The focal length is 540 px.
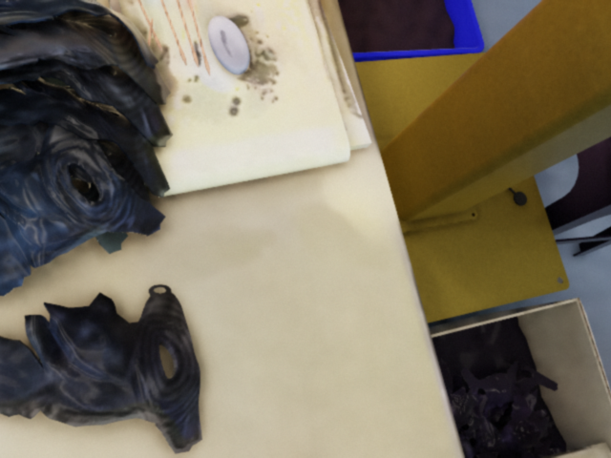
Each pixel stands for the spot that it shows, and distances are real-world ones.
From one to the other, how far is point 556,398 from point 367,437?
0.860 meters

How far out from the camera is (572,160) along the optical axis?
1495 mm

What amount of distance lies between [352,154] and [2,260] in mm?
273

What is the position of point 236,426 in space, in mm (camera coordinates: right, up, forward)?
(-48, -137, 375)

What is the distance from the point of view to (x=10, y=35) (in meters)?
0.339

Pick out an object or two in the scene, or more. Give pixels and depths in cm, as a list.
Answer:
- cardboard box (583, 433): 105.0 cm

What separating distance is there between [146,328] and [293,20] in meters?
0.274

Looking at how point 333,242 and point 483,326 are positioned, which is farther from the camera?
point 483,326

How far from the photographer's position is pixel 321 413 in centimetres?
39.4

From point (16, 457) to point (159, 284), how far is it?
0.138 metres

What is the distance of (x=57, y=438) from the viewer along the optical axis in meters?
0.343

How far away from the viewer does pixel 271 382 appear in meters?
0.390

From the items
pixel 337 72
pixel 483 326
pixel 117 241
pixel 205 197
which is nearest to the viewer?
pixel 117 241

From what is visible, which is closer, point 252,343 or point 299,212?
point 252,343

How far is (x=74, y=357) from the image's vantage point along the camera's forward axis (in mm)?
327

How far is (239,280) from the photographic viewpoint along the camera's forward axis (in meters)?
0.402

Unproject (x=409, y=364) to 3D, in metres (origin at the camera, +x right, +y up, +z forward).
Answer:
(0.080, -0.106, 0.423)

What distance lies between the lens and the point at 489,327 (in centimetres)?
114.7
